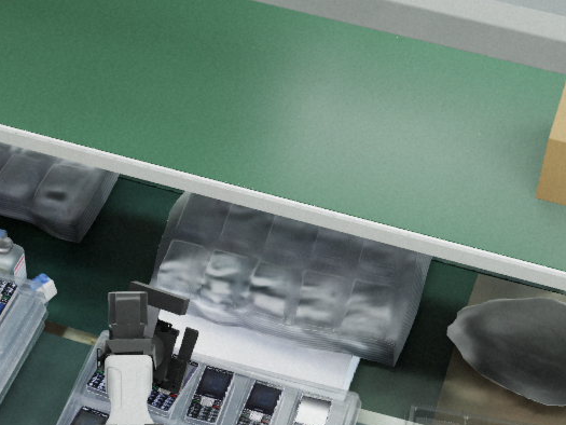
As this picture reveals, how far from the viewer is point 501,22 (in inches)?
69.27

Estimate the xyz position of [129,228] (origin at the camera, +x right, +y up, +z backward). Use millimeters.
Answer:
(-283, -29, -2889)

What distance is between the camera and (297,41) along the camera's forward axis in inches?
102.39

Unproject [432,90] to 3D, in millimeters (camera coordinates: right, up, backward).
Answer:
(243, 198, -2526)

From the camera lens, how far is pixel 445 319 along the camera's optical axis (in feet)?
9.073

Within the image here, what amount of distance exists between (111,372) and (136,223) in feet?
2.537

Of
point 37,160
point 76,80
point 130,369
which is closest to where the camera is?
point 130,369

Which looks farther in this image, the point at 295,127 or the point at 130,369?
the point at 295,127

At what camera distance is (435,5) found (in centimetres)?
177.5

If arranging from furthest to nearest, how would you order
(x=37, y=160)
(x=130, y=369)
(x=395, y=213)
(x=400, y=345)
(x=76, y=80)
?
(x=37, y=160)
(x=400, y=345)
(x=76, y=80)
(x=395, y=213)
(x=130, y=369)

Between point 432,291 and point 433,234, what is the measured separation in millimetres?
561

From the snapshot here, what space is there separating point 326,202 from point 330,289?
0.406 metres

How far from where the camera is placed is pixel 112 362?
2168 mm

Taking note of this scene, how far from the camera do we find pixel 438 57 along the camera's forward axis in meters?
2.593

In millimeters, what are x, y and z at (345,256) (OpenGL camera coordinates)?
(111, -77, -2760)

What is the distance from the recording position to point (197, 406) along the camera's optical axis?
8.216ft

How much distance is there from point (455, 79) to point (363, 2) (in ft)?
2.573

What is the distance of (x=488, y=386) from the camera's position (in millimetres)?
2647

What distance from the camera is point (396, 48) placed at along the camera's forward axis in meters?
2.605

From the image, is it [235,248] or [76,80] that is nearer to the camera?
[76,80]

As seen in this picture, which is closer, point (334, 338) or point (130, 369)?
point (130, 369)

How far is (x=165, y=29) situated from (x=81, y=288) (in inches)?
19.51

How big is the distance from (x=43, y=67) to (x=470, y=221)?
735 mm
